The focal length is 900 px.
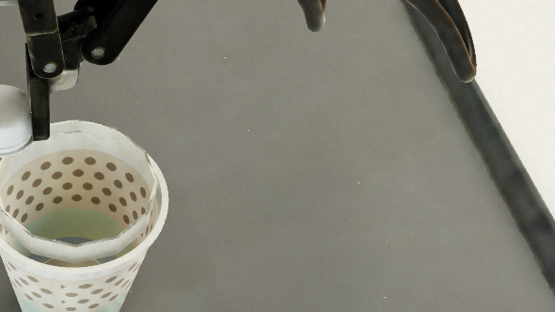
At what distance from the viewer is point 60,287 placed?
1.386ft

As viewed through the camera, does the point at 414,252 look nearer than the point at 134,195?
No

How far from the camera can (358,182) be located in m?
0.62

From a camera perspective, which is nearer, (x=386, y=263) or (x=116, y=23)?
(x=116, y=23)

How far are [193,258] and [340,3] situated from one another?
11.26 inches

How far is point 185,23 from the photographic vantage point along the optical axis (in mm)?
695

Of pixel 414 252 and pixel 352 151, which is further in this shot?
pixel 352 151

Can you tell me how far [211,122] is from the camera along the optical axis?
24.89 inches

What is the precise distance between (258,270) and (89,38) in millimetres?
266

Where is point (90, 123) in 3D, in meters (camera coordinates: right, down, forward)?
(-0.095, -0.016, 0.453)

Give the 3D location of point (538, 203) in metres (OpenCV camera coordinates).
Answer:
(0.171, 0.031, 0.615)

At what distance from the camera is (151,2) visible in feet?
1.05

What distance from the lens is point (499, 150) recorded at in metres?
0.65

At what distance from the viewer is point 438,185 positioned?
24.98 inches

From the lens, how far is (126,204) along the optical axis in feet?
1.59

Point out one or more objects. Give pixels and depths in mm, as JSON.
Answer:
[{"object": "cup", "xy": [71, 197], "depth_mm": 492}]

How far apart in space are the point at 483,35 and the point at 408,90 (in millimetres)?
107

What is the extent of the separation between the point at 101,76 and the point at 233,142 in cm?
10.9
